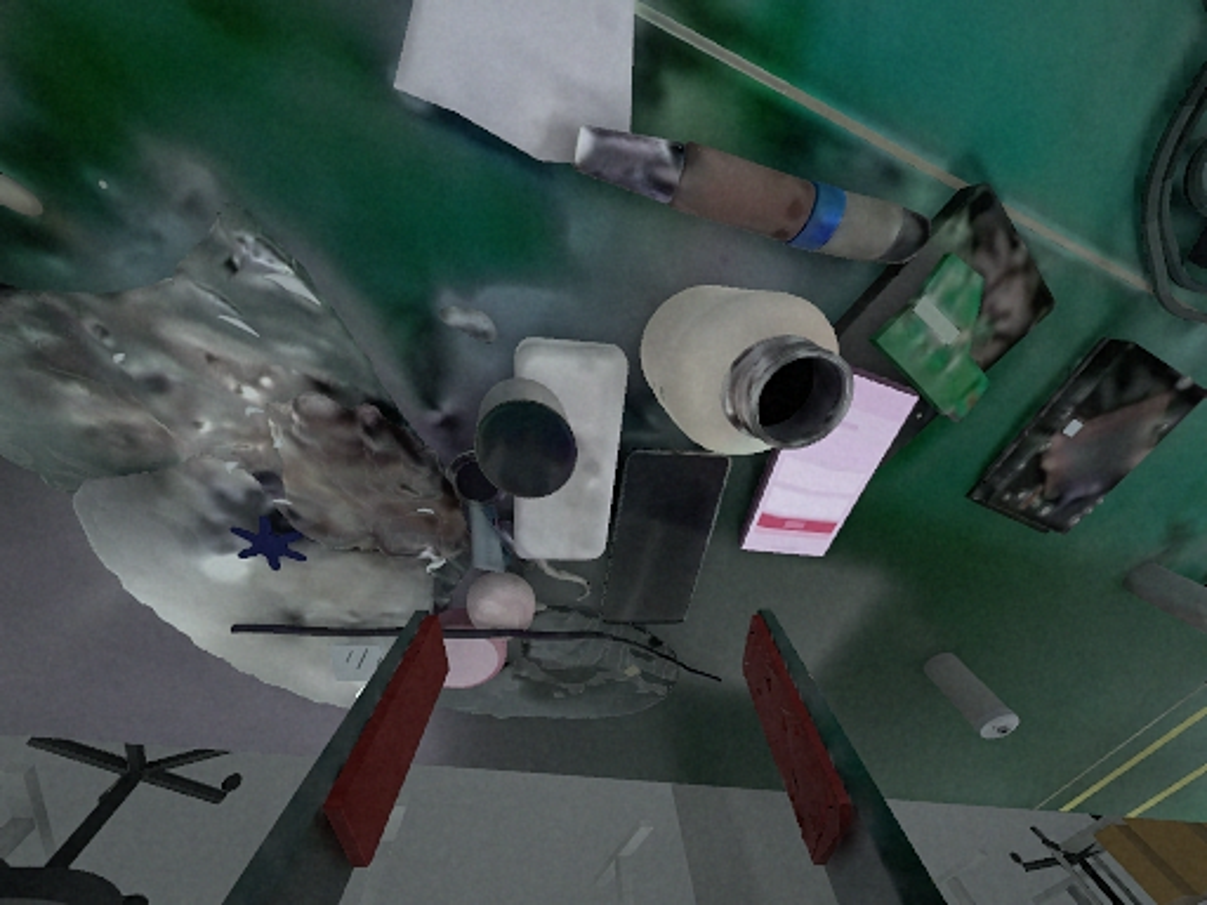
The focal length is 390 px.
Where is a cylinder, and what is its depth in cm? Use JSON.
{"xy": [533, 448], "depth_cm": 19.2}
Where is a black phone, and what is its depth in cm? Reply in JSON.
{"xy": [670, 522], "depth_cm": 29.3}
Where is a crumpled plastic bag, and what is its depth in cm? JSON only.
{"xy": [288, 479], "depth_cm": 22.8}
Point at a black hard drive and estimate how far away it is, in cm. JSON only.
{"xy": [1005, 265], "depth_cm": 23.2}
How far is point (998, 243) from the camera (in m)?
0.226
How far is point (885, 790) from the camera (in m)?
0.528
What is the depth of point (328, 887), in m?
0.067
